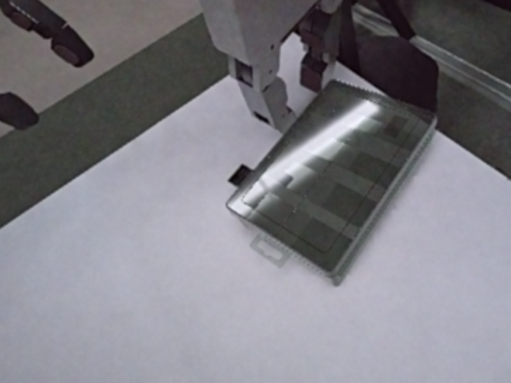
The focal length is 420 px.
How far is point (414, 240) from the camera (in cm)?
39.9
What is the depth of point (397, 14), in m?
1.49
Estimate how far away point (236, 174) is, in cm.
46.1
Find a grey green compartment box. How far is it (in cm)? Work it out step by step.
Position in the image: (355, 129)
Opposite edges: (279, 139), (387, 210)
Apparent span = √((387 - 279)² + (210 - 139)²) = 129 px
Actual span ≈ 13.7 cm
Distance = focal length × actual span / apparent span = 420 × 13.7 / 129 = 44.6 cm
